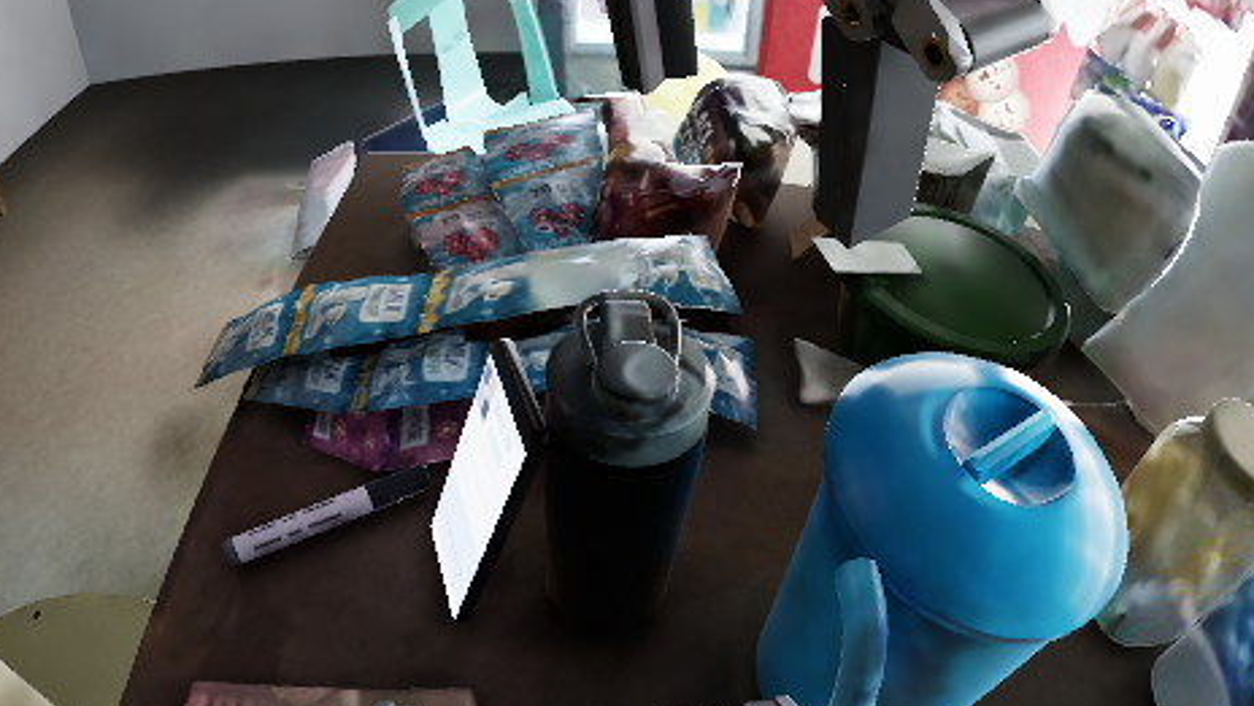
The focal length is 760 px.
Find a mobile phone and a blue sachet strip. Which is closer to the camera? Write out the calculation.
Mobile phone: at (501, 420), depth ≈ 35.7 cm
Blue sachet strip: at (520, 279), depth ≈ 51.9 cm
Depths: 35.7 < 51.9
Closer to the camera: mobile phone
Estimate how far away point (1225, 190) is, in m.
0.330
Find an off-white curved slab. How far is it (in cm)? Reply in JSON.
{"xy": [1247, 301], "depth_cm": 34.2}
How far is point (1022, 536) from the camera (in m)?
0.224
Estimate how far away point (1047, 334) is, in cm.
47.9
